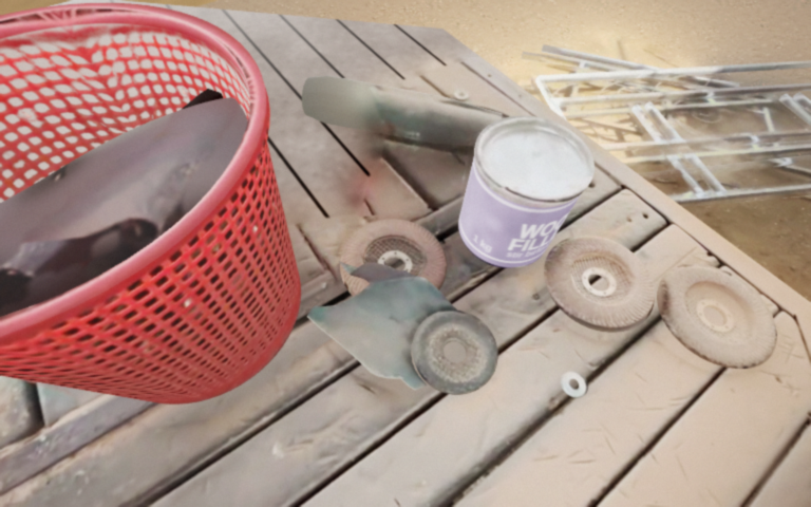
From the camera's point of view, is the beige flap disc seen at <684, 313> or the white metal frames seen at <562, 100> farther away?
the white metal frames
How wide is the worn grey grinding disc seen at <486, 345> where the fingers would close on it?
around 3.3 in
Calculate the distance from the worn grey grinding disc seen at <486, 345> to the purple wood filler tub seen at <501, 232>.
around 4.4 in
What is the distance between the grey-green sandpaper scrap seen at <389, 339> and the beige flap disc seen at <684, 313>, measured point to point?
around 12.1 in
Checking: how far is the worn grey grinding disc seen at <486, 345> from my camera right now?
around 14.9 in
